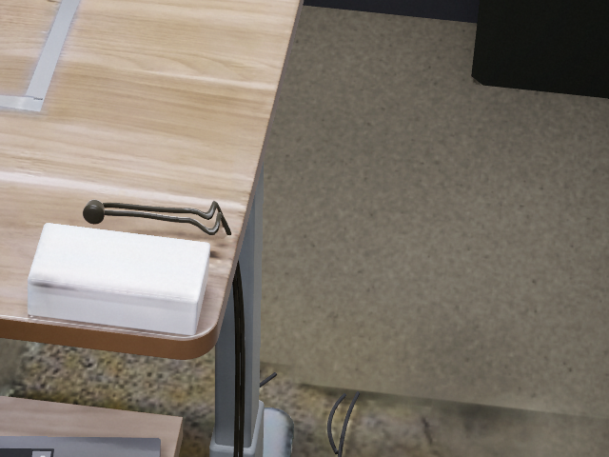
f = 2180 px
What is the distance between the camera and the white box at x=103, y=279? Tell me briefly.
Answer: About 5.8ft from the camera.
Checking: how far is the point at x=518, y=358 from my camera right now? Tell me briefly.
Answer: Somewhere near 9.9ft.
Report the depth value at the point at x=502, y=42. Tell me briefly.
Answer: That's 11.1ft.
